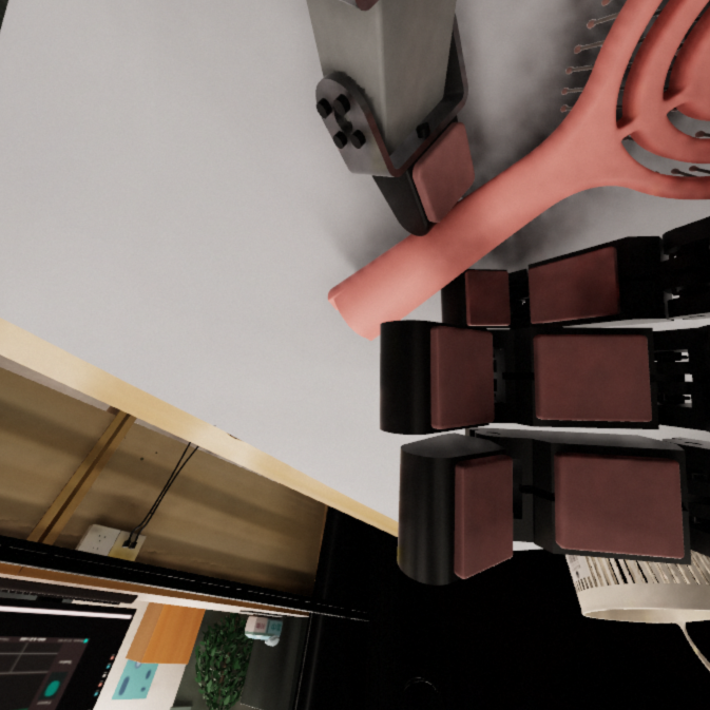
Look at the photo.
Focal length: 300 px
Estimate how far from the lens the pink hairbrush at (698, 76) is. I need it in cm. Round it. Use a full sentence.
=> The pink hairbrush at (698, 76) is at a depth of 7 cm.
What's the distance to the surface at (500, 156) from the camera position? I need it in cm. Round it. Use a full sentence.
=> The z-distance from the camera to the surface at (500, 156) is 12 cm.
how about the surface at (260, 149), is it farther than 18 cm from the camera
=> Nope
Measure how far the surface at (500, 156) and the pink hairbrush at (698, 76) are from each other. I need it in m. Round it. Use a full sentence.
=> The surface at (500, 156) and the pink hairbrush at (698, 76) sit about 0.05 m from each other.
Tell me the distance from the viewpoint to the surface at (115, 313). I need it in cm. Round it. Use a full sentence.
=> The estimated depth of the surface at (115, 313) from the camera is 20 cm.
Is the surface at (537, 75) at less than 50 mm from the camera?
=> Nope
